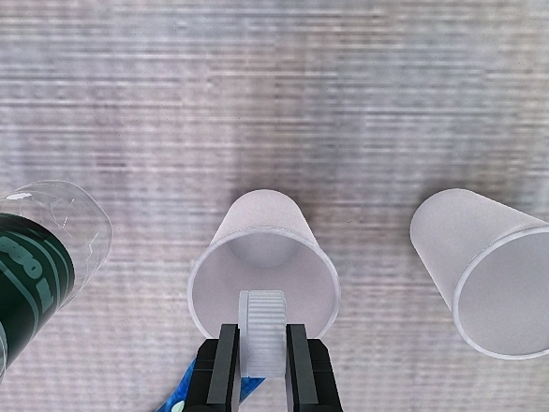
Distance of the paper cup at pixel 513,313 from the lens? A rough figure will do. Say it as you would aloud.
Eight inches.
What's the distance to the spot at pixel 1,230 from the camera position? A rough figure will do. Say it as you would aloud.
Six inches.
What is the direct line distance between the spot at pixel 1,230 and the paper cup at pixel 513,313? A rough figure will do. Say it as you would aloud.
Ten inches.
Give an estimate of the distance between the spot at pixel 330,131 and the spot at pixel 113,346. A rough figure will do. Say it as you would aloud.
Eight inches.
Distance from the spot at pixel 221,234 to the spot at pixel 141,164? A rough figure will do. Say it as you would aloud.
Four inches.
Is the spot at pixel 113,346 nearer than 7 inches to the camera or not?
Nope.
